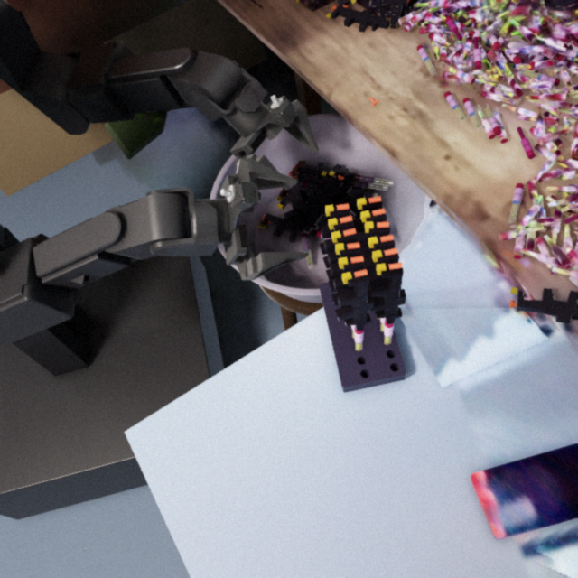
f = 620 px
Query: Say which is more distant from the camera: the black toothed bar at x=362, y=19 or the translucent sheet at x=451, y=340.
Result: black toothed bar
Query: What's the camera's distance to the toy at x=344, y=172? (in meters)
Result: 1.037
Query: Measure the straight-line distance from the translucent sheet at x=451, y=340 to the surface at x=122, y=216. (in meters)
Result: 0.439
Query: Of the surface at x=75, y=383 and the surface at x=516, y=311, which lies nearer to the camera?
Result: surface at x=516, y=311
